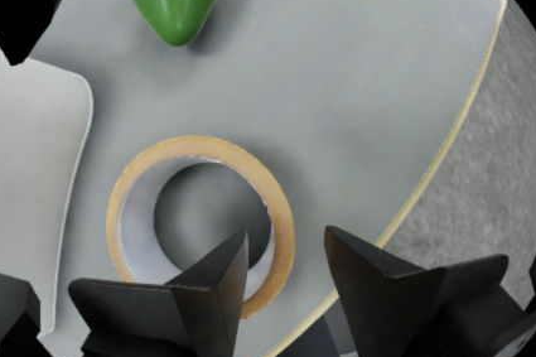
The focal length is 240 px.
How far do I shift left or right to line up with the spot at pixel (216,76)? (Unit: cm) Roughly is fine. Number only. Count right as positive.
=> -4
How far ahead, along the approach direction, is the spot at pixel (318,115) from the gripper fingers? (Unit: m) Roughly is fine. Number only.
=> 0.05
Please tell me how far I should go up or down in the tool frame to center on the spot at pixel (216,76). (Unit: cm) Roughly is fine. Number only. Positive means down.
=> -8
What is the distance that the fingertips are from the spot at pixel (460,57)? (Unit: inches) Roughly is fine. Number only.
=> 9
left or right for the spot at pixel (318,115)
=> right
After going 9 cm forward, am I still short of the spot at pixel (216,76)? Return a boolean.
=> False
